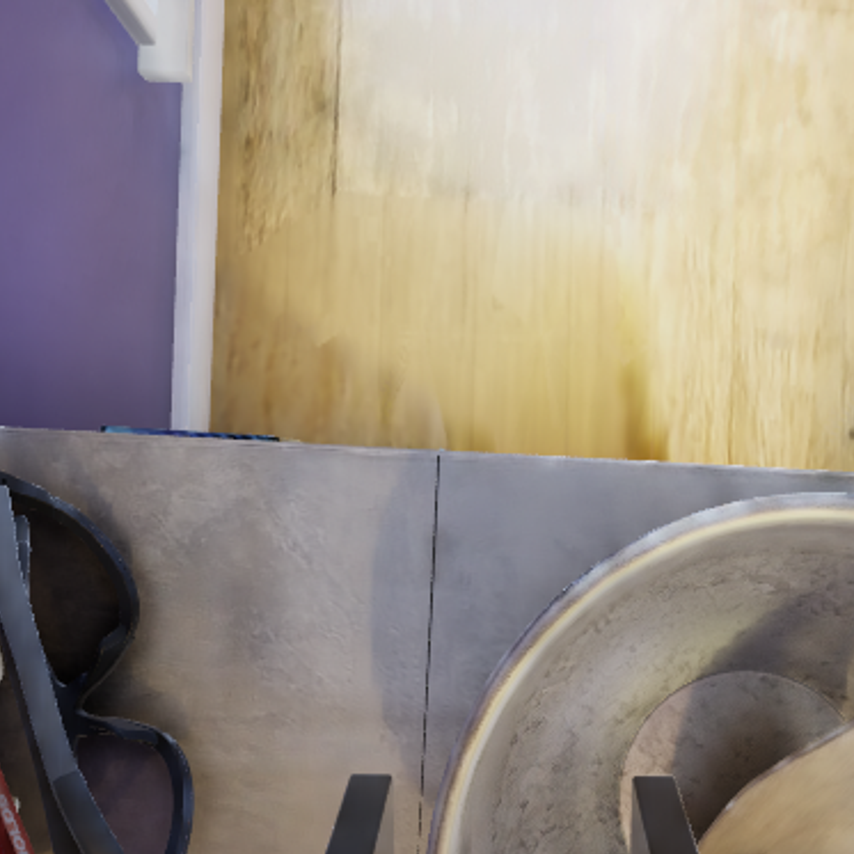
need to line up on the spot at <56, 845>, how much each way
Left by 0.118 m, down by 0.051 m

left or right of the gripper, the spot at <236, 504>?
Left

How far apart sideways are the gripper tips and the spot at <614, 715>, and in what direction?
Right by 0.032 m

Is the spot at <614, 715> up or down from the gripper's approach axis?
Down

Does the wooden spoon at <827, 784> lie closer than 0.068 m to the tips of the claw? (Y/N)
N

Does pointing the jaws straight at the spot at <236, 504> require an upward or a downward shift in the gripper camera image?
Up

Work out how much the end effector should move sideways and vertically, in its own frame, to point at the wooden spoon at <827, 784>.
Right by 0.089 m, down by 0.047 m

